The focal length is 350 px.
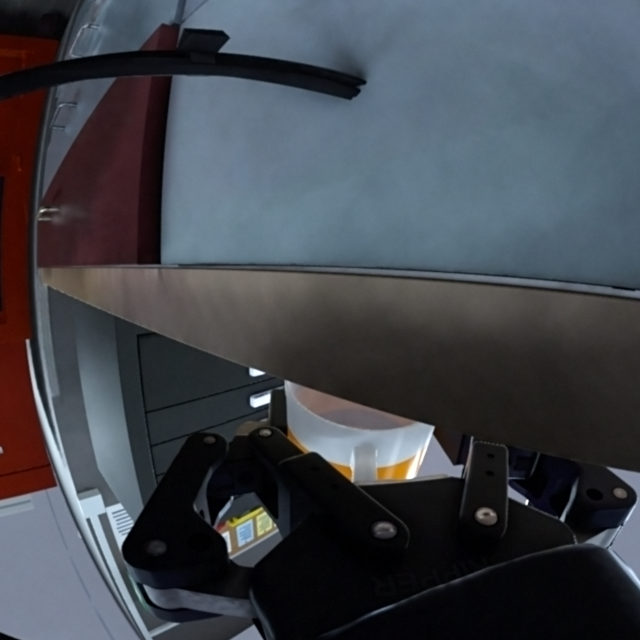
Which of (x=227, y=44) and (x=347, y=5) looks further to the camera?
(x=227, y=44)

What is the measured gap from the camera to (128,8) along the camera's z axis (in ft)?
0.69

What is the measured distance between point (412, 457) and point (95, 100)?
1.368ft

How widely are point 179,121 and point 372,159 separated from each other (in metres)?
0.12

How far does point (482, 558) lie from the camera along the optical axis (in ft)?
0.20

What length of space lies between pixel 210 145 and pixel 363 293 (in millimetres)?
98

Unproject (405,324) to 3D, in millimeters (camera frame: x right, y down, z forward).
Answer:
(21, 1, 84)

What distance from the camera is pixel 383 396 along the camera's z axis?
0.09 metres

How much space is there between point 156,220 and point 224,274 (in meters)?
0.07

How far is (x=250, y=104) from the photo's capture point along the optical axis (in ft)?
0.37

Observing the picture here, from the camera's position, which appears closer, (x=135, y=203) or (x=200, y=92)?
(x=200, y=92)

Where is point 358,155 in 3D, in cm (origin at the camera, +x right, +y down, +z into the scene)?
(1.1, -4.5, 8.9)

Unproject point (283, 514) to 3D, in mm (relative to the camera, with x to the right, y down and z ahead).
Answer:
(-10, 59, 94)

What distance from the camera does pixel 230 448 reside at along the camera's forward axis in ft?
0.36

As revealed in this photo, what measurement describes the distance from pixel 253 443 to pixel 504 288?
0.09 meters

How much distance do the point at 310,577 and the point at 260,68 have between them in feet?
0.39

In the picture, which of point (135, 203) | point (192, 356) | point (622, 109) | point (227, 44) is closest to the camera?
point (622, 109)

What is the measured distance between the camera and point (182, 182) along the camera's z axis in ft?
0.49

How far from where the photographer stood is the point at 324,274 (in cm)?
9.8

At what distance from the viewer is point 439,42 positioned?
2.64 inches

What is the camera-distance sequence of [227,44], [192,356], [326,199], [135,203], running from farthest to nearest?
[192,356], [135,203], [227,44], [326,199]

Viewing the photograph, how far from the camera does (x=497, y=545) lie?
6.4cm

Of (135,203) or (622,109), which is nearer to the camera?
(622,109)
